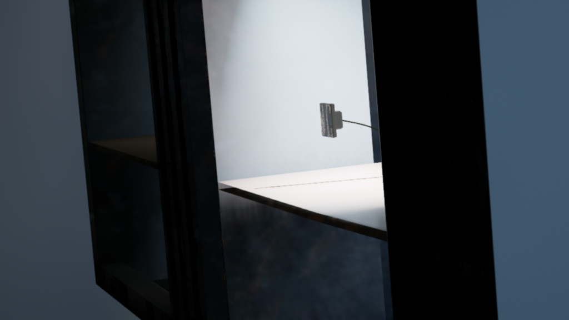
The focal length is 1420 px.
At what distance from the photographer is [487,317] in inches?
112.36

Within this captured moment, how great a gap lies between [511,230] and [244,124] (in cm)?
200.4

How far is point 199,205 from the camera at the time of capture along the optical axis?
4988 mm

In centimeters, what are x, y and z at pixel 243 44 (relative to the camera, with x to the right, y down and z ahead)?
(-13.7, -38.3, 468.6)

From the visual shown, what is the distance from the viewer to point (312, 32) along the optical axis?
4759mm

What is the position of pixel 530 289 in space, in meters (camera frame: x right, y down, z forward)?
(0.491, 0.258, 2.829)

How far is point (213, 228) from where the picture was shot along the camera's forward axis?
16.440 ft

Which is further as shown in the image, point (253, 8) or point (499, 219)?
point (253, 8)

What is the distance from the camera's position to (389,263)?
332.2 centimetres

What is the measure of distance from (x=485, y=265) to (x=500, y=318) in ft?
0.360

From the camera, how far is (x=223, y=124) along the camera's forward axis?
4683 mm

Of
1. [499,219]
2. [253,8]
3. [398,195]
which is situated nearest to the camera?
[499,219]

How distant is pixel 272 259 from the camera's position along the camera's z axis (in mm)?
4771

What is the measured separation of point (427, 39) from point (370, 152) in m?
1.887

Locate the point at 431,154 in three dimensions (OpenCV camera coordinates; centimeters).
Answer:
(34.6, -1.4, 334.1)

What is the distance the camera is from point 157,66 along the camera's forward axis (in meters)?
5.470

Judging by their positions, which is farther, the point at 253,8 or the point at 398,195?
the point at 253,8

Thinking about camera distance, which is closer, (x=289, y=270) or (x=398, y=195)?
(x=398, y=195)

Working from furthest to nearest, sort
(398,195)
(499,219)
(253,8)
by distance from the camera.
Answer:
1. (253,8)
2. (398,195)
3. (499,219)

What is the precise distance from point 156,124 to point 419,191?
251.0 cm

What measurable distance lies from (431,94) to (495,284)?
0.443m

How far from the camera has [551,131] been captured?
2.819 meters

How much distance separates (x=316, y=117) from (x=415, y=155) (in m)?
1.477
